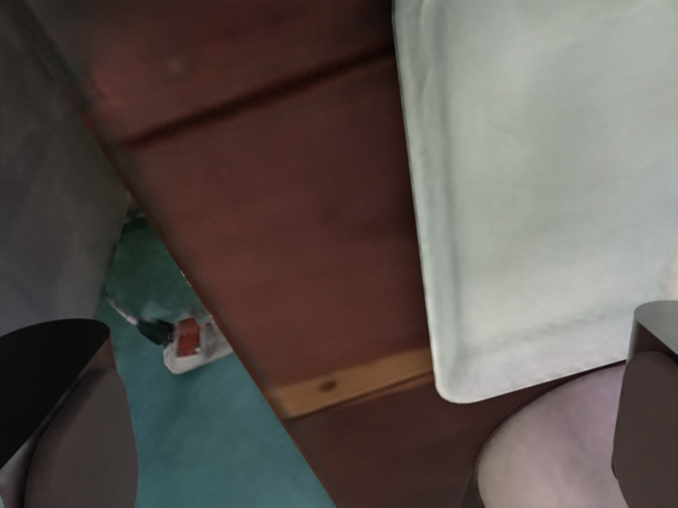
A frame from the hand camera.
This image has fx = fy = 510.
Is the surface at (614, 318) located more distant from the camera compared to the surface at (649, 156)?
yep
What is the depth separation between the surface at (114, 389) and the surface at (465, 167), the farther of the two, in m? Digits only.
0.115
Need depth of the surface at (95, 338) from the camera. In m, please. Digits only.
0.090
